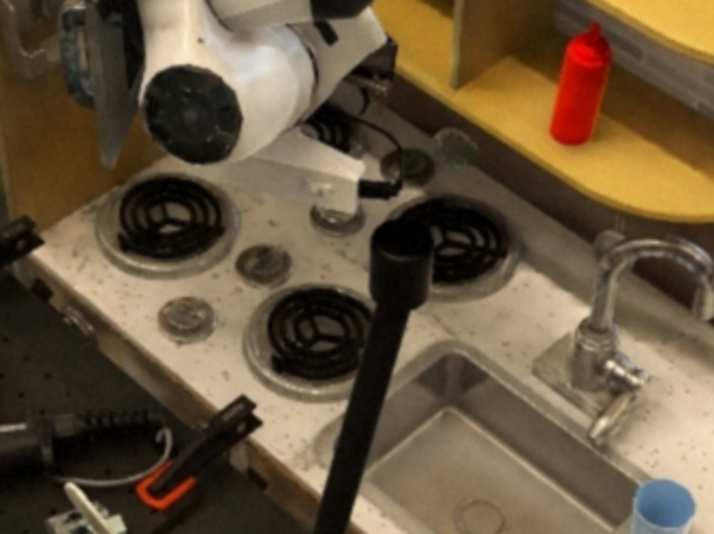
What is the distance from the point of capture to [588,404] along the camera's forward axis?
5.082 feet

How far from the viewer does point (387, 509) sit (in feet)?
4.872

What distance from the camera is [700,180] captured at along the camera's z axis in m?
1.406

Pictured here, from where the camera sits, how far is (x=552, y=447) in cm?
156.9

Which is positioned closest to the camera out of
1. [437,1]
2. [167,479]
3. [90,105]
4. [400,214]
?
[167,479]

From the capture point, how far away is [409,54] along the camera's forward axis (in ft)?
4.942

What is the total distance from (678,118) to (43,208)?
1.958ft

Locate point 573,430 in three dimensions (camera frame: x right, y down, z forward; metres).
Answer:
(0.184, 0.139, 1.545)

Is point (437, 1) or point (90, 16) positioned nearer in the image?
point (90, 16)

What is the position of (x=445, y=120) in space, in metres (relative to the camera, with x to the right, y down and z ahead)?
(0.087, -0.143, 1.769)

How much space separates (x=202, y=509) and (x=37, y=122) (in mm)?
457

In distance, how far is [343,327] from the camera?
1.603 m

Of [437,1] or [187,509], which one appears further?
[437,1]

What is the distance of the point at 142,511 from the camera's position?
51.07 inches

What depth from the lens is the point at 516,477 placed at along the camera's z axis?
62.85 inches

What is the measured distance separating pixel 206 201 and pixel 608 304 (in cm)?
42.8

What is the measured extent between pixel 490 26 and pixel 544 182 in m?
0.280
